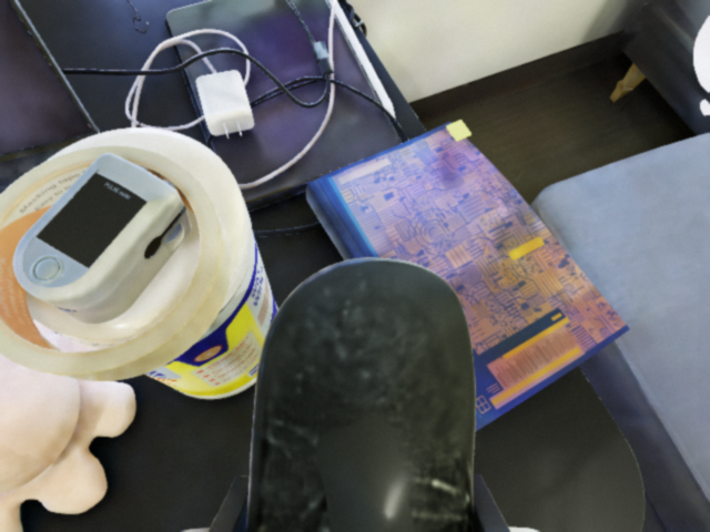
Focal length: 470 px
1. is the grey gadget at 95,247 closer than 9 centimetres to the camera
Nope.
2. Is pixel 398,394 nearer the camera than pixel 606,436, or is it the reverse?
Pixel 398,394.
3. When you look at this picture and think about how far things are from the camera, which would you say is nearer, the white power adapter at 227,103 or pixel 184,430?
Pixel 184,430.
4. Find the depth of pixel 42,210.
About 20 centimetres.
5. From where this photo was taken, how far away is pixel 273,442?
About 13 centimetres.
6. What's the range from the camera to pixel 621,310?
About 75 centimetres.
